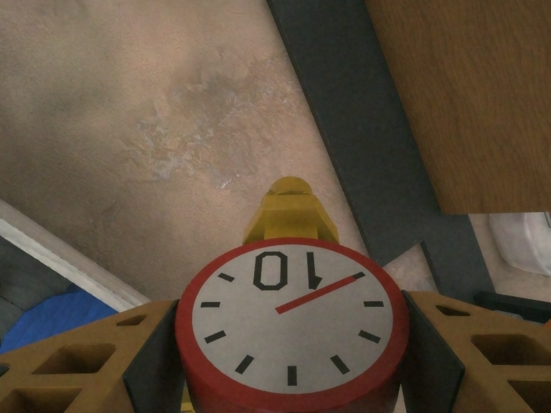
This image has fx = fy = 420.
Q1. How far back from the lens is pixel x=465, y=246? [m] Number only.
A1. 0.388

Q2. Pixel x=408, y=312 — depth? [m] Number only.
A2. 0.084

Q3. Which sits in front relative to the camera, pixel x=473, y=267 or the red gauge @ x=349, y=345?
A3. red gauge @ x=349, y=345

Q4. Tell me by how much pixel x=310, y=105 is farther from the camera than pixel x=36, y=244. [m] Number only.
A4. 0.178

